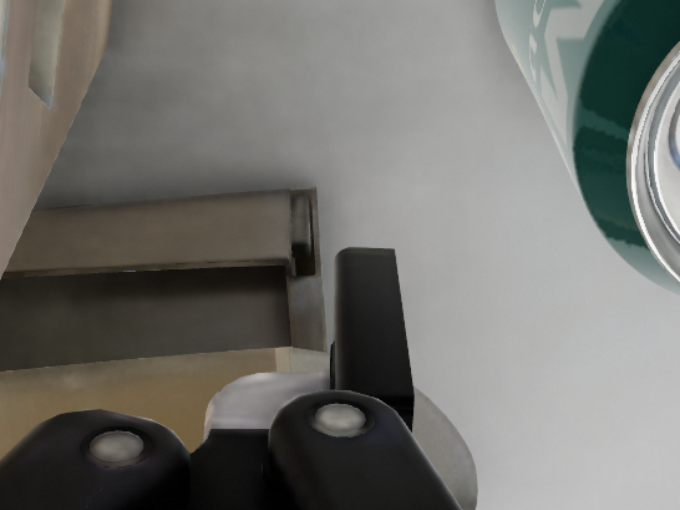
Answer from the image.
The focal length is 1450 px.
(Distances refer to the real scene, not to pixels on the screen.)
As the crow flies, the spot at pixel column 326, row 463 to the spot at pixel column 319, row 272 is 0.19 meters.
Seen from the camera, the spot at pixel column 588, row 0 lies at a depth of 0.23 meters.
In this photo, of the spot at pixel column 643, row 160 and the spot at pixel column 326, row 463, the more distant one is the spot at pixel column 643, row 160.
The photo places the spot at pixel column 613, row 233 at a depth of 0.23 meters.
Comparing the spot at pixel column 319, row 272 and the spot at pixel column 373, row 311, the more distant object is the spot at pixel column 319, row 272.
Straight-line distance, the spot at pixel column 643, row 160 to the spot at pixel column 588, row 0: 0.03 meters.
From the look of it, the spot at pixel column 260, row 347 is 0.33 meters from the camera.
